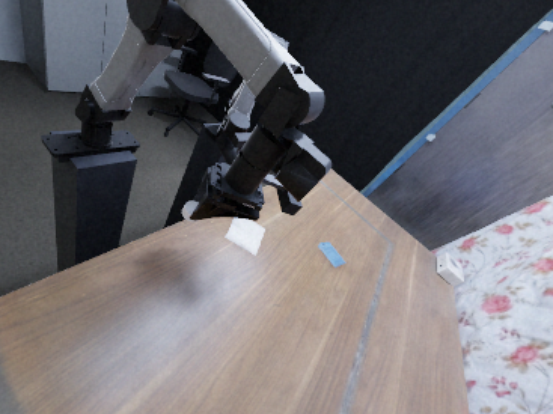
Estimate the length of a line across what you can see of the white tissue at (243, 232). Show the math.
True span ~ 8.8 cm
Endpoints: (230, 226), (260, 241)
Span in pixels = sqrt((260 - 230)**2 + (241 - 226)**2) = 34 px
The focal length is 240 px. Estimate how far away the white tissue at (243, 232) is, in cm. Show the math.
Depth = focal length * true span / span in pixels = 240 * 8.8 / 34 = 62.1 cm
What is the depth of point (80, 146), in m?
0.55
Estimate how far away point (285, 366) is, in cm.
42.3
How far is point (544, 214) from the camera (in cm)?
86.3
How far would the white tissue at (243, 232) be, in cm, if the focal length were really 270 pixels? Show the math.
Depth = focal length * true span / span in pixels = 270 * 8.8 / 34 = 69.9 cm
